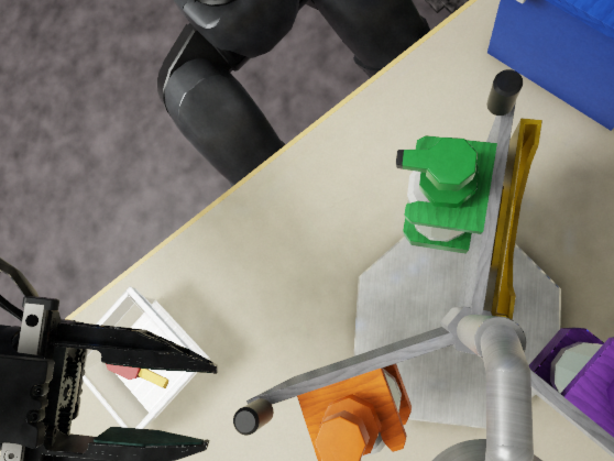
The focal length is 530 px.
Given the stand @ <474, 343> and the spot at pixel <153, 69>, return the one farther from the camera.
the spot at pixel <153, 69>
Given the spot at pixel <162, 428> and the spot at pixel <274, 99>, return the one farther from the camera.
the spot at pixel <274, 99>
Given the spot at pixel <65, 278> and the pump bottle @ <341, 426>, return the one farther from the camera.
the spot at pixel <65, 278>
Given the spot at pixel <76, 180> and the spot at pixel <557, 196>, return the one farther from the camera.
the spot at pixel <76, 180>
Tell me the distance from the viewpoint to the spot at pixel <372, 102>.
48 centimetres
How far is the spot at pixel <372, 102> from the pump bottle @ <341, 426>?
32 centimetres
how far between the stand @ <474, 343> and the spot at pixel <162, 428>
38 centimetres
